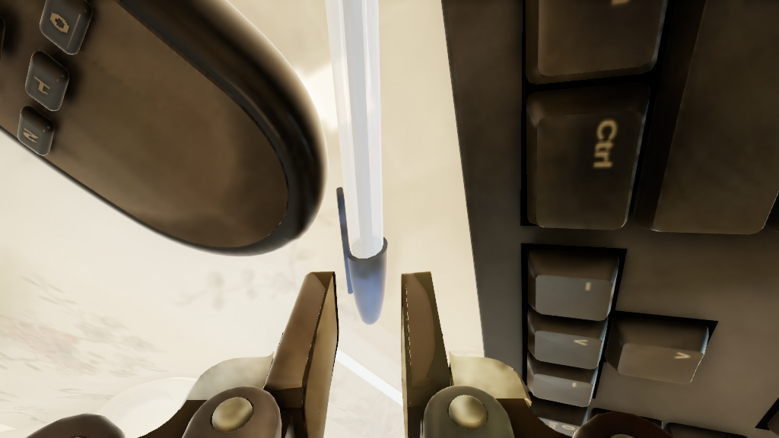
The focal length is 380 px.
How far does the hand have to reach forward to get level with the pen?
9 mm.
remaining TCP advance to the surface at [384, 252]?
13 mm.
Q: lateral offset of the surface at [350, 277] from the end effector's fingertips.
Left by 6 mm.
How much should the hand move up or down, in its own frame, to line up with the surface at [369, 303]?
Down by 11 mm.
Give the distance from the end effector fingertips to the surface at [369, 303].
20 mm.
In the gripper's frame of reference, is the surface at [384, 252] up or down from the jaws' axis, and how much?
Up by 8 mm.
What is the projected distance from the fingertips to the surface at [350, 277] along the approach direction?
13 mm.
